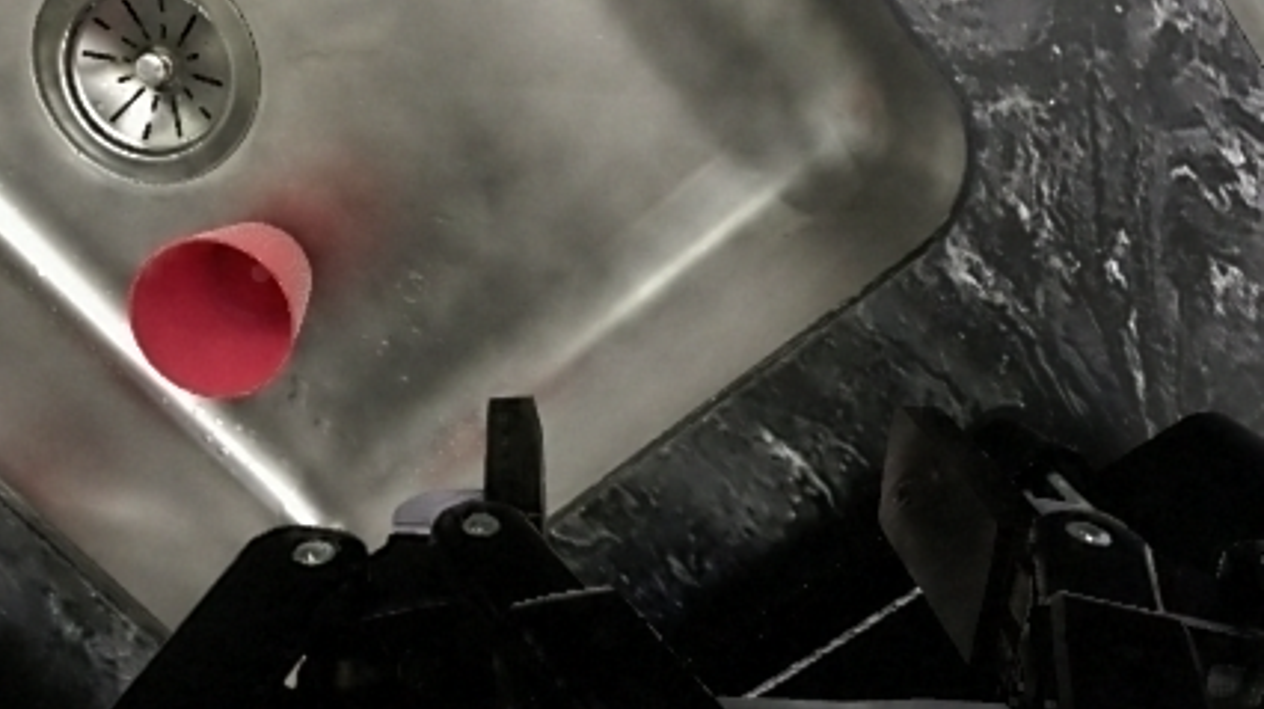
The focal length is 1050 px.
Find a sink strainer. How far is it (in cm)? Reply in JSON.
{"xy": [135, 54], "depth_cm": 54.8}
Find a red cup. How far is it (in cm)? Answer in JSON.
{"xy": [182, 301], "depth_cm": 52.9}
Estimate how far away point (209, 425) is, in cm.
58.1
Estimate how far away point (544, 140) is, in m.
0.531
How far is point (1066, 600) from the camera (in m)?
0.100
